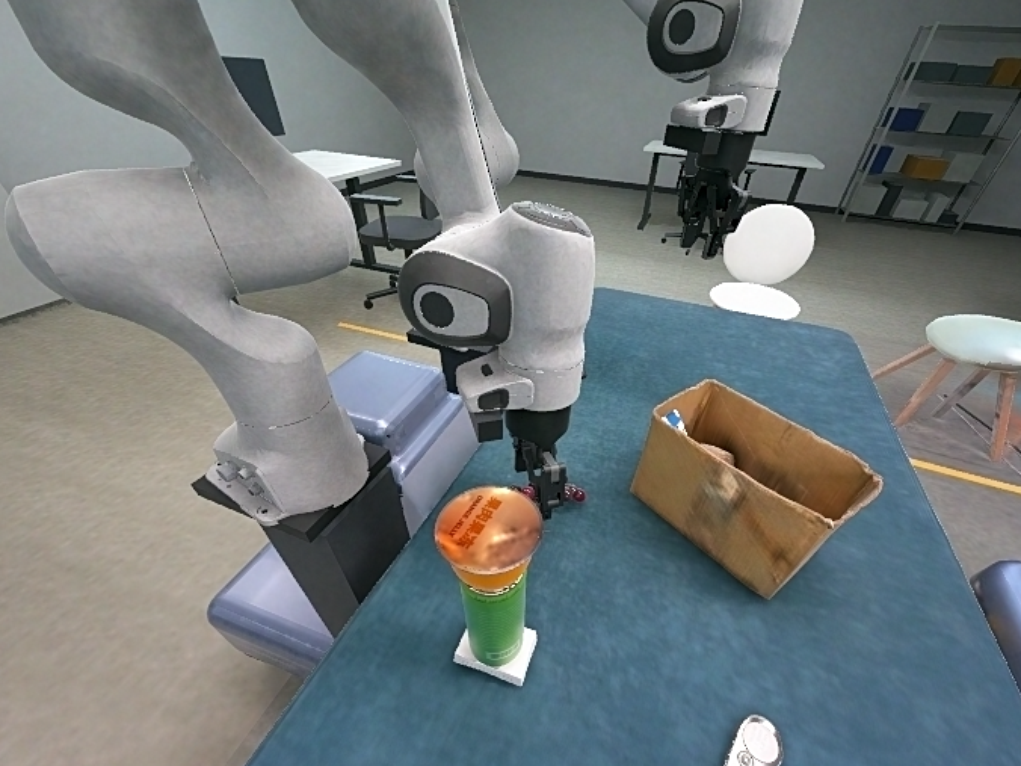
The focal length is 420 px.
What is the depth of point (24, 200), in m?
0.30
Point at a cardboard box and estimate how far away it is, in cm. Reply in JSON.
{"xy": [771, 499], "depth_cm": 45.0}
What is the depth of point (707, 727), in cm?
41.0
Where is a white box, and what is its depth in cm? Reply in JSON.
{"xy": [462, 654], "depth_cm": 42.9}
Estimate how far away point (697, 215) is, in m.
0.70
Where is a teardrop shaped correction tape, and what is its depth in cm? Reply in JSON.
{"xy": [752, 751], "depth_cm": 38.7}
